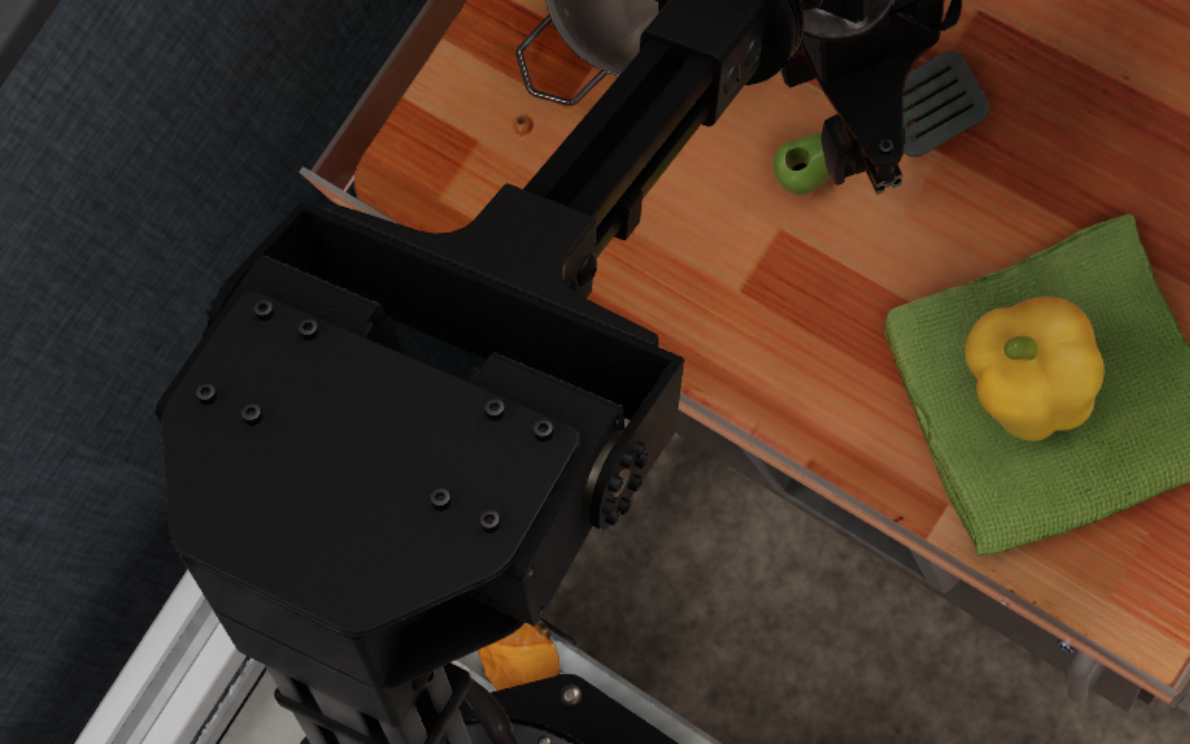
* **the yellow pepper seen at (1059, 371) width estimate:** 45 mm.
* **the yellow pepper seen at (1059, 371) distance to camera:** 709 mm.
